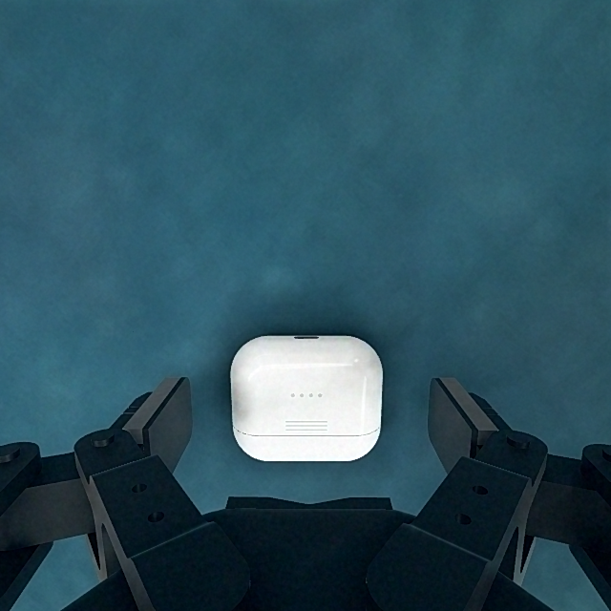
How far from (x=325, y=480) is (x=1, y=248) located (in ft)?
0.49

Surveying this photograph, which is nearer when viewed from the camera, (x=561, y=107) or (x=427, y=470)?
(x=561, y=107)

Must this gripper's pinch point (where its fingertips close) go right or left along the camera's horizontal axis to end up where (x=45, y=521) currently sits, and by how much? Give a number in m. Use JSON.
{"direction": "left", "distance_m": 0.058}

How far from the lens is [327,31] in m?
0.14

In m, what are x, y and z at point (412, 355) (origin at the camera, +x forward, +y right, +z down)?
(0.167, 0.040, 0.019)

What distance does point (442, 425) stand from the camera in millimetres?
132

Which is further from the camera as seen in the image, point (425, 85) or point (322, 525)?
point (425, 85)

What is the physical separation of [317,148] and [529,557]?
129 millimetres

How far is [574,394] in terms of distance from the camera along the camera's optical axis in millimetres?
170

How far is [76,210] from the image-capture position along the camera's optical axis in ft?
0.51

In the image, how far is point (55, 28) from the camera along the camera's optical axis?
0.468ft

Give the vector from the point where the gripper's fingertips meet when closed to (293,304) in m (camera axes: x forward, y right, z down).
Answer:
(0.012, -0.006, -0.033)

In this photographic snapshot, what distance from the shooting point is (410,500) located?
0.18 m

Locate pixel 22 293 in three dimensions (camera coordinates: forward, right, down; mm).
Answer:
(162, -104, -4)

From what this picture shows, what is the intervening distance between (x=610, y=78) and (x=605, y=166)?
28 mm

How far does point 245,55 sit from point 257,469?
0.494ft

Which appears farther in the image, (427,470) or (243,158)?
(427,470)

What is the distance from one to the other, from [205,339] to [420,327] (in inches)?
3.15

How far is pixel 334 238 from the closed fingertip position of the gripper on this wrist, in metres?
0.06

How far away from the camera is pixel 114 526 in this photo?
0.07m

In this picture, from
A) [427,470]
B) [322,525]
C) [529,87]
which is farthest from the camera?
[427,470]

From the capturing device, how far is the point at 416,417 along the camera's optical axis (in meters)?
0.17

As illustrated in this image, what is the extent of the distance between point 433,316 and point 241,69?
0.354 feet

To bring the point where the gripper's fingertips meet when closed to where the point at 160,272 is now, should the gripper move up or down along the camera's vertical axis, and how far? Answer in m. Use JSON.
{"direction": "up", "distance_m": 0.044}

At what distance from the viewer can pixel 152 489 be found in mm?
77

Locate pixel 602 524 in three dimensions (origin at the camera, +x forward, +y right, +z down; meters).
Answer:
(0.093, 0.062, 0.046)

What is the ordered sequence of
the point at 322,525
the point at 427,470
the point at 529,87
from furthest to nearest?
the point at 427,470, the point at 529,87, the point at 322,525
